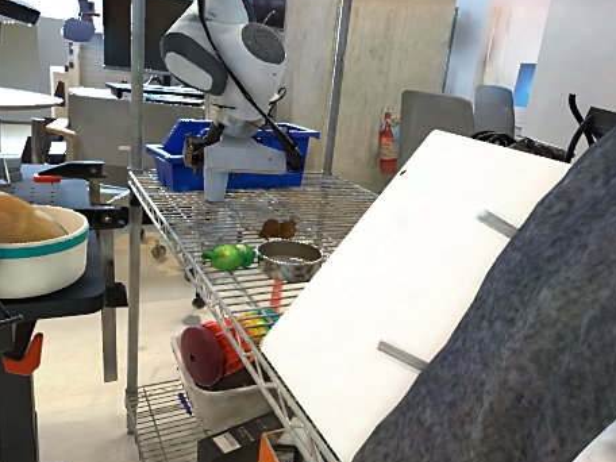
Of the spot at (527, 381) and the spot at (378, 457), the one farther from the camera is the spot at (378, 457).
Going straight from the spot at (527, 381) to the spot at (378, 457) covers 4.7 in.
Checking the spot at (68, 211) against the spot at (430, 312), the farther from the camera turns out to be the spot at (68, 211).
